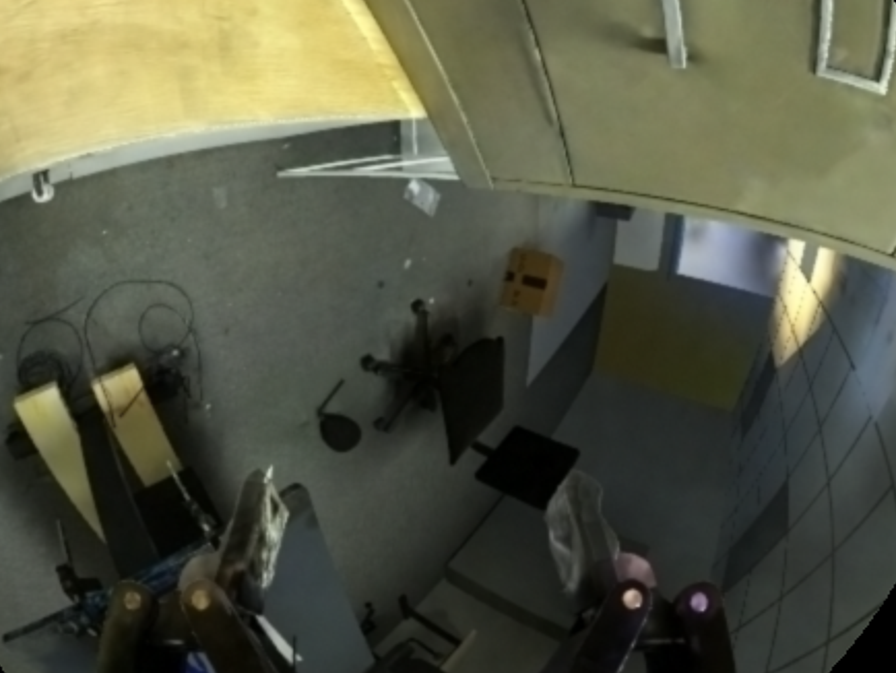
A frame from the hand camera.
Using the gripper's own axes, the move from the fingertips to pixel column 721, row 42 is 17 centimetres right, 16 centimetres up and 12 centimetres forward.
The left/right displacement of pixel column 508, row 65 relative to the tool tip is 7 centimetres right.
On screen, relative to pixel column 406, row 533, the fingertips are higher.
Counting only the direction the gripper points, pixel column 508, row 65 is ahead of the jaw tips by 22 centimetres.
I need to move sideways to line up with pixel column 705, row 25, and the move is 16 centimetres right.
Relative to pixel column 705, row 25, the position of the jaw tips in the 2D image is lower.
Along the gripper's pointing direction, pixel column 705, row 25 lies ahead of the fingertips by 12 centimetres.
